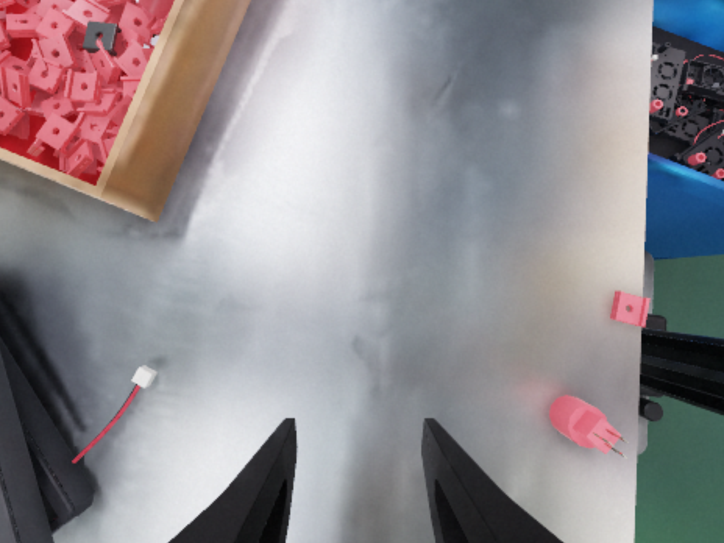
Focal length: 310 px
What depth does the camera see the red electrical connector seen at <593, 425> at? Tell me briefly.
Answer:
I'd say 5.1 in.
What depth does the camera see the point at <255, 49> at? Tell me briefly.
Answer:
I'd say 6.1 in.
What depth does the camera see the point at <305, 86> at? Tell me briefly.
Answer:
I'd say 6.1 in.
